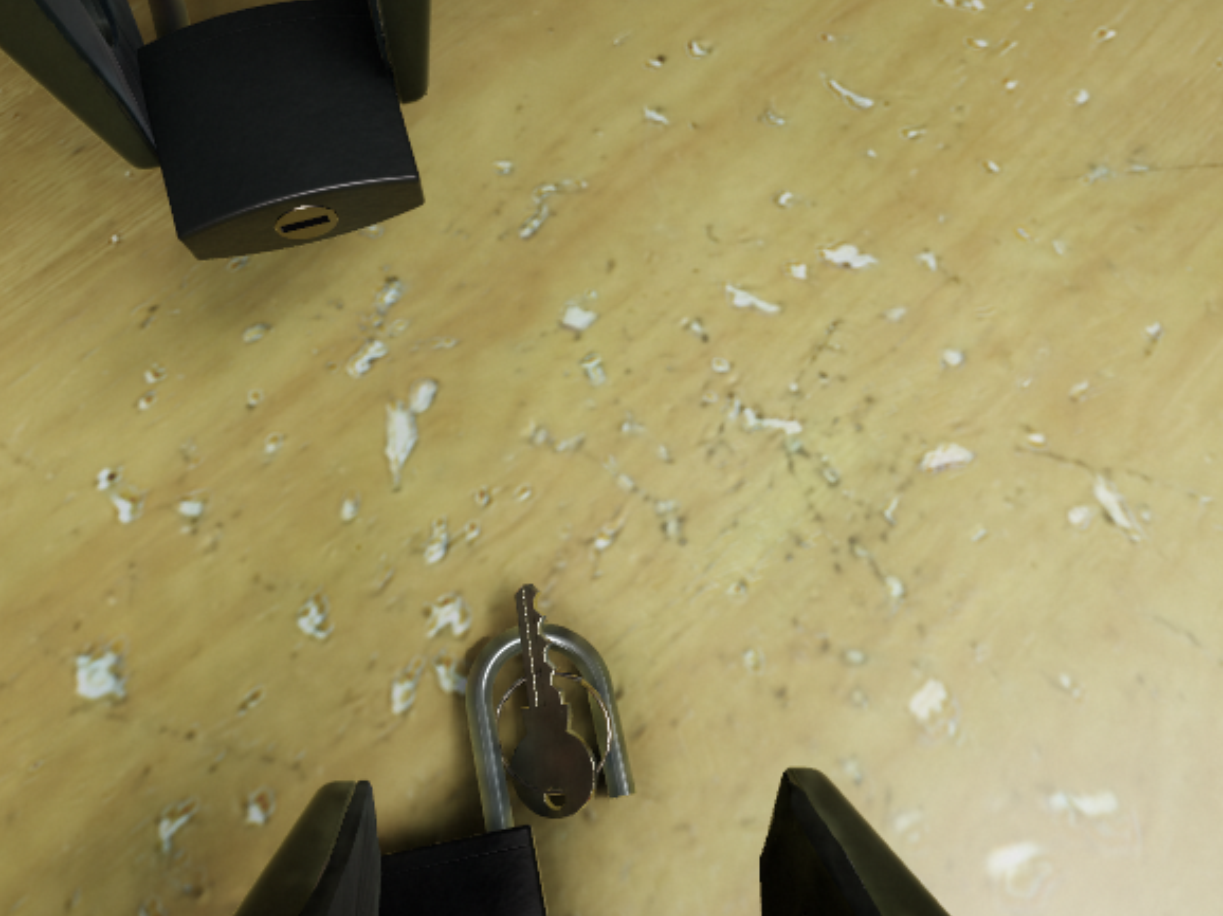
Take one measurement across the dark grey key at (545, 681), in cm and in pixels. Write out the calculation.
Physical size ≈ 4.1 cm
Opposite edges: (528, 584), (570, 816)
Apparent size = √((570 − 528)² + (816 − 584)²) = 236 px
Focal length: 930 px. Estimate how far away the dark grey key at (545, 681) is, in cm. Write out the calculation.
Distance from the camera = focal length × physical size ÷ apparent size = 930 × 4.1 ÷ 236 = 16.2 cm
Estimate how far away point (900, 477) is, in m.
0.186
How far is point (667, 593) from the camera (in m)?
0.178
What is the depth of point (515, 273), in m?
0.204
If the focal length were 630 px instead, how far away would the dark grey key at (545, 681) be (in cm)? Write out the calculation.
Distance from the camera = focal length × physical size ÷ apparent size = 630 × 4.1 ÷ 236 = 10.9 cm
